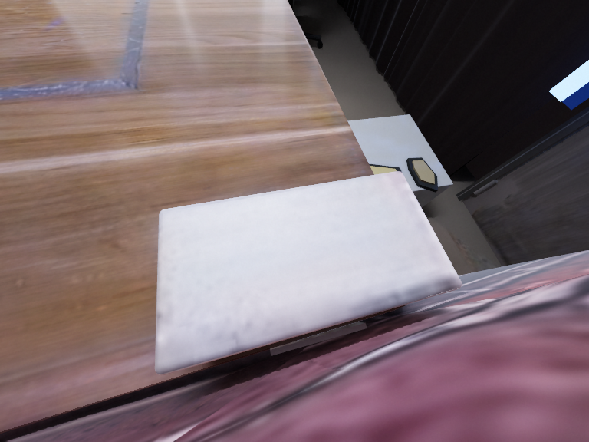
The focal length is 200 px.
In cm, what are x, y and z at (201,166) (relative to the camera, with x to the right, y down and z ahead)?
(-8.0, -4.7, 16.8)

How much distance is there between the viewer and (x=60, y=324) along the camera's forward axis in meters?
0.11

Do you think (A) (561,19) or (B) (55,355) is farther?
(A) (561,19)

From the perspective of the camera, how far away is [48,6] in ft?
0.86

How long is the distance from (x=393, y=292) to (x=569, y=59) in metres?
1.35

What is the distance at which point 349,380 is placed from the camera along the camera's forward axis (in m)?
0.06

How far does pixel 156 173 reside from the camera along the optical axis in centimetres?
16.2

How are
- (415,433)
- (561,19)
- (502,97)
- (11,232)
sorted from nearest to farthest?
(415,433) < (11,232) < (561,19) < (502,97)

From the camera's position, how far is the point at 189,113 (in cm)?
19.4

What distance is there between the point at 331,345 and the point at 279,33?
0.38 m

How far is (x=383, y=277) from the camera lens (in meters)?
0.09

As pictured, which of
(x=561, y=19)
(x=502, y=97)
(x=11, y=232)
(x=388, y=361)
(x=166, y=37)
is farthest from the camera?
(x=502, y=97)

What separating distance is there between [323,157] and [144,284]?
16.8 cm

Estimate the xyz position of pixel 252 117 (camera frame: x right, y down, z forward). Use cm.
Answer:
(-4.3, -10.6, 19.9)

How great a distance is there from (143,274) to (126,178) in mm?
84

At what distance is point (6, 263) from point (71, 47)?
0.851 feet

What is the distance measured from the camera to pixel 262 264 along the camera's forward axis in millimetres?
90

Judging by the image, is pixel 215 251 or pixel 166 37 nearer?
pixel 215 251

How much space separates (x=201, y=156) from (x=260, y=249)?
12.5 cm

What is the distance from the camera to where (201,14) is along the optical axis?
0.921ft

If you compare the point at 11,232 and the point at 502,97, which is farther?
the point at 502,97

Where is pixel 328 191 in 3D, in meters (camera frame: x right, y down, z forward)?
(0.019, -0.017, 0.109)

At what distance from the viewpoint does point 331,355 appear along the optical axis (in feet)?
0.32
